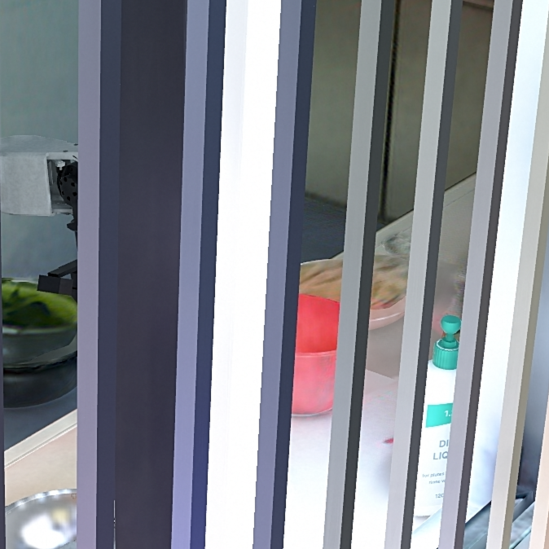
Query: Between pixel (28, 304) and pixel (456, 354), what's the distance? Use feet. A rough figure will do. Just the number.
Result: 7
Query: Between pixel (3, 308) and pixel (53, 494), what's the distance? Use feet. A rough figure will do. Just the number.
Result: 7
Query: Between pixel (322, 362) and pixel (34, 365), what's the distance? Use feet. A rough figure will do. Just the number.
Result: 6
